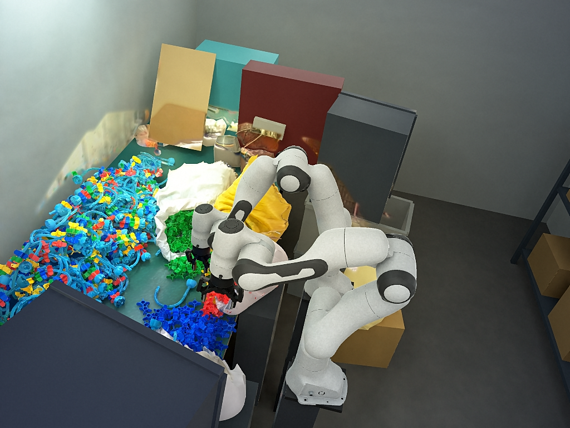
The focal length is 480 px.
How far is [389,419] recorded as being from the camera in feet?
8.759

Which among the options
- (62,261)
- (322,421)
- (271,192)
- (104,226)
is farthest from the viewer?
(322,421)

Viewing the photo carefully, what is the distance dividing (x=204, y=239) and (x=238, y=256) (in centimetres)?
58.0

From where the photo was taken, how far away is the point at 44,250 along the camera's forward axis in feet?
6.548

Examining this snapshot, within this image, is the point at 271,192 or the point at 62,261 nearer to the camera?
the point at 62,261

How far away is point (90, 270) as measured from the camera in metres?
2.048

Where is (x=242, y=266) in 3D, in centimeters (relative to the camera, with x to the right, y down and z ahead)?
(-11.2, 13.9, 127.9)

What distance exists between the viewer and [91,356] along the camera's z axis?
4.445 ft

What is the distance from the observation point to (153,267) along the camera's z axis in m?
2.314

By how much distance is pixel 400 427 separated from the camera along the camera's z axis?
2642mm

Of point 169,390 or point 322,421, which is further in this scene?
point 322,421

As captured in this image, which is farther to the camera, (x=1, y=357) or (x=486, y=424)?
(x=486, y=424)

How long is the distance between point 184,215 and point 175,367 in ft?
4.040

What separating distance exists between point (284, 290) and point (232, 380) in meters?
1.632

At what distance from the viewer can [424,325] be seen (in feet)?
10.661

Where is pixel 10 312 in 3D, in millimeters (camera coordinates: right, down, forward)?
(-1052, 378, 1839)

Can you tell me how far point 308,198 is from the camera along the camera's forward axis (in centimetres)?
287.6

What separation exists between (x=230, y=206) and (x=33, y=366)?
3.974 feet

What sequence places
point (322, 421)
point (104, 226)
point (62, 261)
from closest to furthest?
1. point (62, 261)
2. point (104, 226)
3. point (322, 421)

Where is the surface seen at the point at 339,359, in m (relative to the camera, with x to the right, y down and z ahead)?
(0.331, 0.880, 2.902)

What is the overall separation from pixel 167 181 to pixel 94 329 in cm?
109.2

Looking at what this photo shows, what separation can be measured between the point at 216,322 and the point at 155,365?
28.25 inches

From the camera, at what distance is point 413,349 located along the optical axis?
10.108ft
